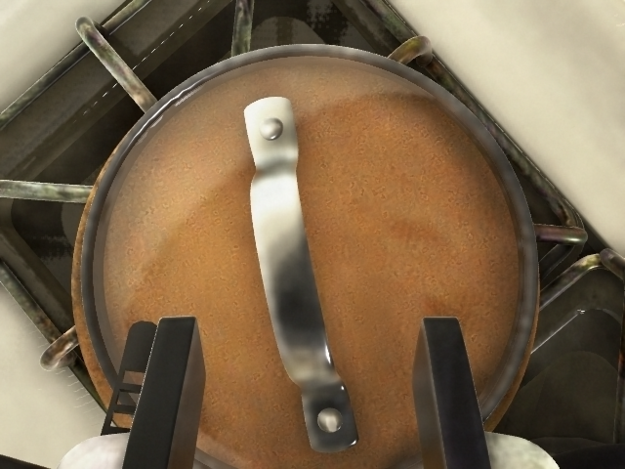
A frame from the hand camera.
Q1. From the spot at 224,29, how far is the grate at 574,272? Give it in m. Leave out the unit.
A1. 0.197

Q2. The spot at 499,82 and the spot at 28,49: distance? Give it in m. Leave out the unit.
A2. 0.219

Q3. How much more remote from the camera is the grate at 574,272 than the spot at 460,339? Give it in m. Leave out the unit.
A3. 0.158

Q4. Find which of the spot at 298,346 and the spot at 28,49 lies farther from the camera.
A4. spot at 28,49

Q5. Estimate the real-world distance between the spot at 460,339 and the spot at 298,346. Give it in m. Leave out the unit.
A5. 0.083

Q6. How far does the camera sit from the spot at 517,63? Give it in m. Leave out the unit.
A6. 0.293

